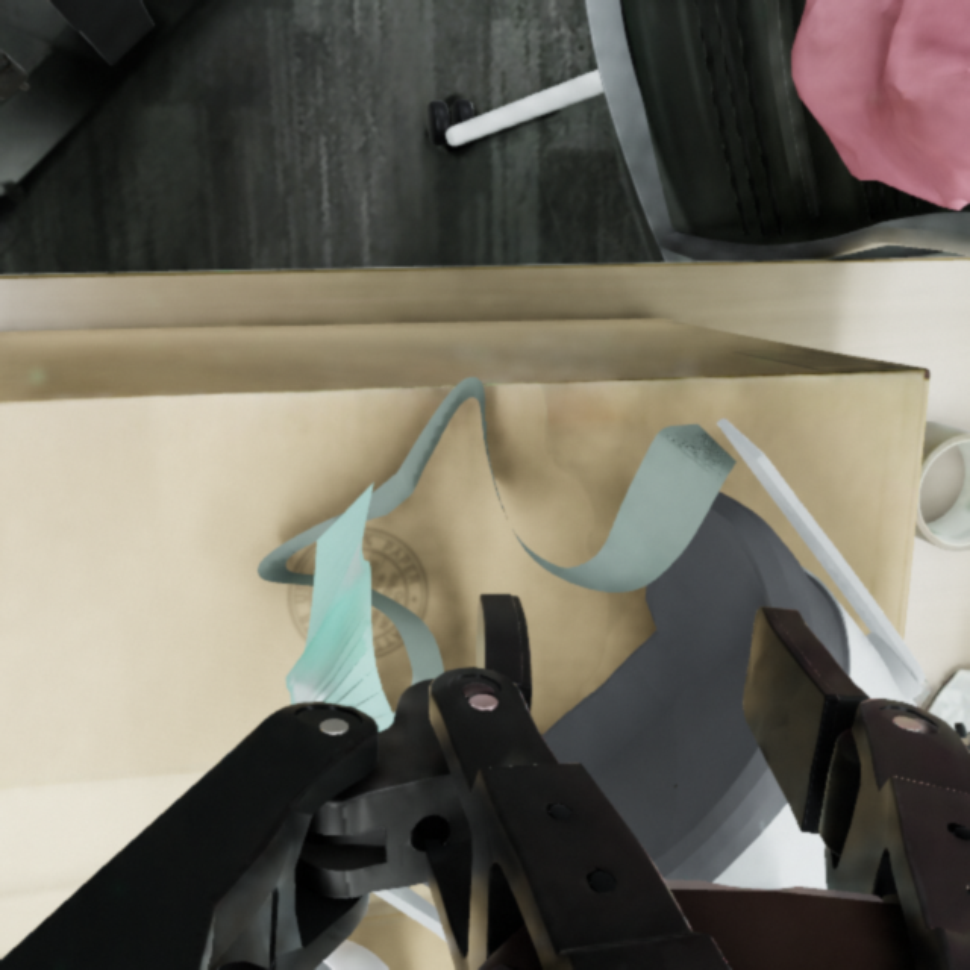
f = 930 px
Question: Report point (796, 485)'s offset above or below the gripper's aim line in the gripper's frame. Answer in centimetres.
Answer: 2.6 centimeters down.

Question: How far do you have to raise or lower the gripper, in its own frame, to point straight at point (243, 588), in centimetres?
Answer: 5.1 centimeters down.

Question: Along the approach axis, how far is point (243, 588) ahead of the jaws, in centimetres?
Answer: 15.6 centimeters.

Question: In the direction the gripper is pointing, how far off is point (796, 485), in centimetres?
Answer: 20.2 centimeters.

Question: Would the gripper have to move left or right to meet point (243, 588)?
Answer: Left.

